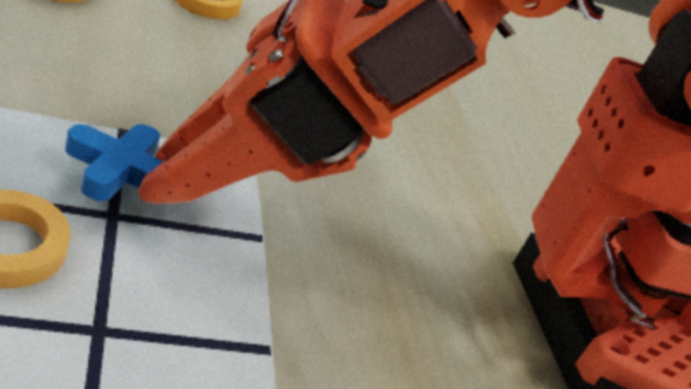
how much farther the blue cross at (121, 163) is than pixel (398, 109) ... 54mm
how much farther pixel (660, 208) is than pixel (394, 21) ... 57mm
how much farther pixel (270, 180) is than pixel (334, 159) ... 100mm
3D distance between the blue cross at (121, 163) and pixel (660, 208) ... 202mm
